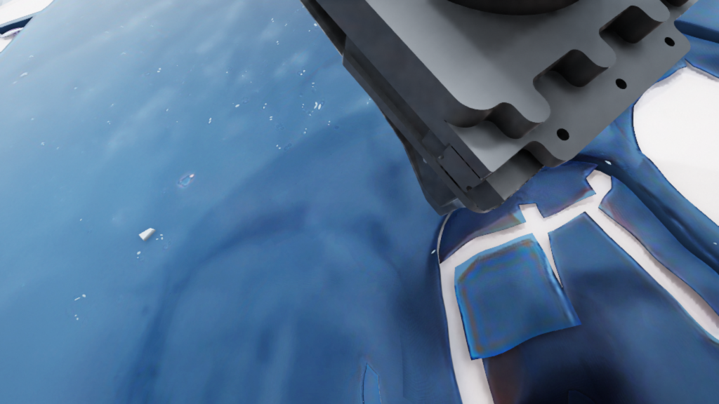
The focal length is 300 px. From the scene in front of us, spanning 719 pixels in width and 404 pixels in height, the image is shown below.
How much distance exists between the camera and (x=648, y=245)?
0.653ft

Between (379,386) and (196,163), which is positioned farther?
(196,163)

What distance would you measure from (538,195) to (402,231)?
0.109m

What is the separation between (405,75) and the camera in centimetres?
5.3

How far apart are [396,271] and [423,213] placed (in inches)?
1.94

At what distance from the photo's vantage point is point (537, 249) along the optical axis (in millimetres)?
212

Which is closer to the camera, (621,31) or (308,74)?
(621,31)

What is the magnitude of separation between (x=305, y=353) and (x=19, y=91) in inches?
23.09

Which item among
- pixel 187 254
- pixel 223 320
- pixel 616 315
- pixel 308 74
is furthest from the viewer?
pixel 308 74

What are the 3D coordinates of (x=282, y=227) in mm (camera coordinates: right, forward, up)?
(-64, 248, -21)

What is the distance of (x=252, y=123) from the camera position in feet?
1.032

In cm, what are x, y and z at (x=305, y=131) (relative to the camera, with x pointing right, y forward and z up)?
(-5.3, 29.4, 6.9)

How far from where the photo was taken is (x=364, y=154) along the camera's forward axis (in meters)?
0.269

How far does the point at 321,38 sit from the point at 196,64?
16.9 cm

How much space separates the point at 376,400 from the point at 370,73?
19.7 centimetres

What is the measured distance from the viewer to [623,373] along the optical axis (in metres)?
0.167

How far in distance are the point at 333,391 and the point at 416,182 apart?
0.526 feet

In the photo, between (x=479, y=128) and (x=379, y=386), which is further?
(x=379, y=386)

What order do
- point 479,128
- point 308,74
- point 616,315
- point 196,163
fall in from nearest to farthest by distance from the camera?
point 479,128 → point 616,315 → point 196,163 → point 308,74

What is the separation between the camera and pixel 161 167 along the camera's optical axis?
30.9 cm

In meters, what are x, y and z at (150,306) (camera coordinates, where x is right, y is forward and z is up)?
(-0.165, 0.237, -0.082)

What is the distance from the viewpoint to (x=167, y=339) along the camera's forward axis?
0.223 m

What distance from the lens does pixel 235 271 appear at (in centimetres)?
23.9
